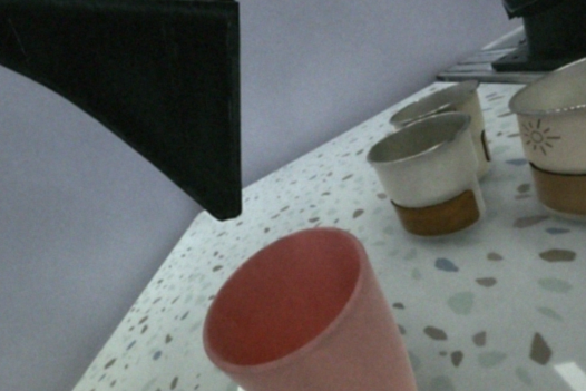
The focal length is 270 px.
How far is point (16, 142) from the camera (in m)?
0.471
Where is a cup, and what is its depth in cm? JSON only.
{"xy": [430, 186], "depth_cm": 20.7}
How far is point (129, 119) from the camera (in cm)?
10.8
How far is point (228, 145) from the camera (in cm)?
11.8
